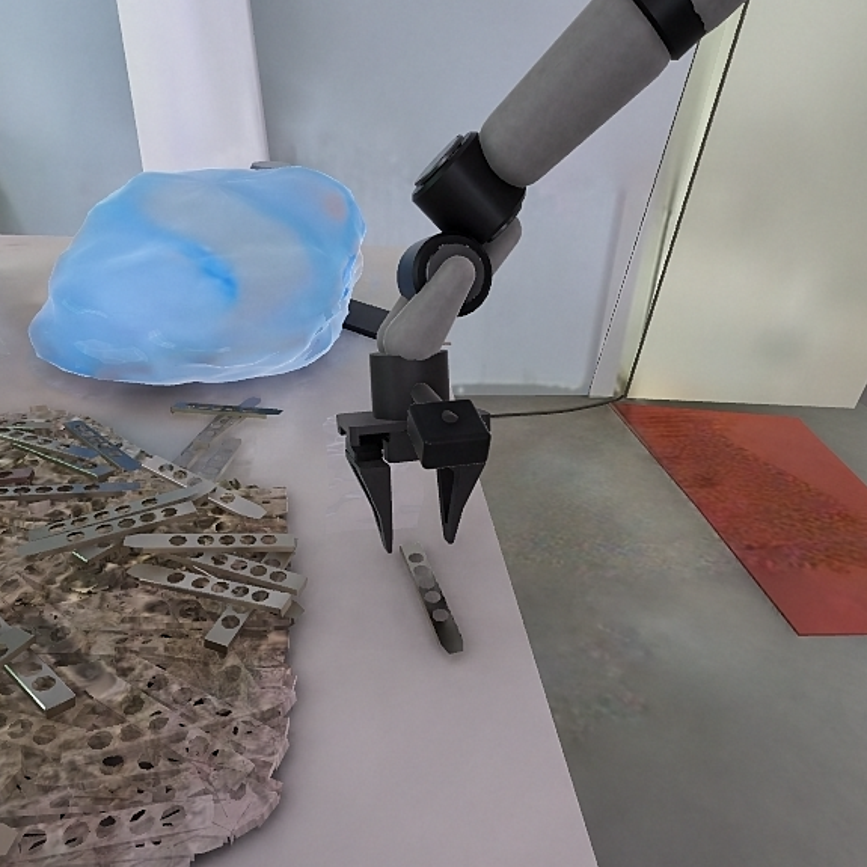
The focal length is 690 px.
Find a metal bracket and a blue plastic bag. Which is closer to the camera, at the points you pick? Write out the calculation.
Metal bracket: pixel (445, 628), depth ≈ 48.3 cm
Blue plastic bag: pixel (237, 240), depth ≈ 77.1 cm
Compare the depths: 48.3 < 77.1
Closer: metal bracket
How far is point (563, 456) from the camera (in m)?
2.235
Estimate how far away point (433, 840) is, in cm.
36.3
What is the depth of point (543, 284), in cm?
238.9
